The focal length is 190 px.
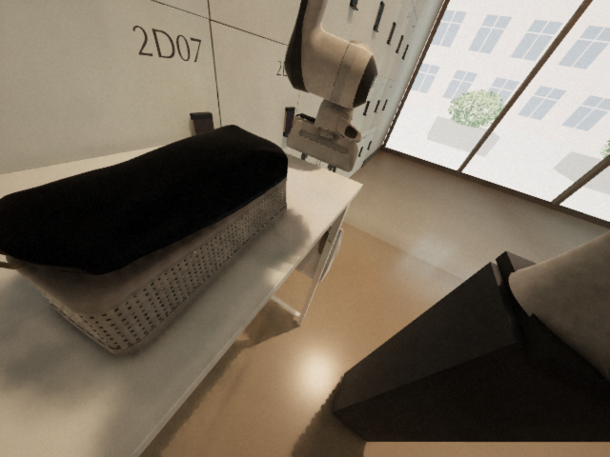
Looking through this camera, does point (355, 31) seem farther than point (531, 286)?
Yes

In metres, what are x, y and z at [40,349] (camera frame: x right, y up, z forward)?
(-0.187, -0.086, 0.132)

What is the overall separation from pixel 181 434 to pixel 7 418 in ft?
2.507

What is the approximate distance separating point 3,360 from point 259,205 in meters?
0.212

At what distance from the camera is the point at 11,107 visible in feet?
0.798

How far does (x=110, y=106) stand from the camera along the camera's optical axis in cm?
31.7

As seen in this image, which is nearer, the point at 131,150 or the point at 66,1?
the point at 66,1

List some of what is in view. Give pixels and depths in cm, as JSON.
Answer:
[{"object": "black pencil case", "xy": [134, 216], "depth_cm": 11.5}]

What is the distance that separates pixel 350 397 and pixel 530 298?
23.38 inches

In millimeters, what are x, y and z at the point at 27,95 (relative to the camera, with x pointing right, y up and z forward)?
(-369, 177, 249)

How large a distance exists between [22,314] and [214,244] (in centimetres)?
14.8

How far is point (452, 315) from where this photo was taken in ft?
1.063

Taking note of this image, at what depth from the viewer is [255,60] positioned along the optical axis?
50.9 centimetres

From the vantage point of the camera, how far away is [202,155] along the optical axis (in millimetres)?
161

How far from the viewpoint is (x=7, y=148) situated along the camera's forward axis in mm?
253

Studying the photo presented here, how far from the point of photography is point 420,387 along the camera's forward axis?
33.3 cm

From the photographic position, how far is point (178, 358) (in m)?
0.142

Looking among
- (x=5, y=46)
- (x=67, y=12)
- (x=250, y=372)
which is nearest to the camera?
(x=5, y=46)
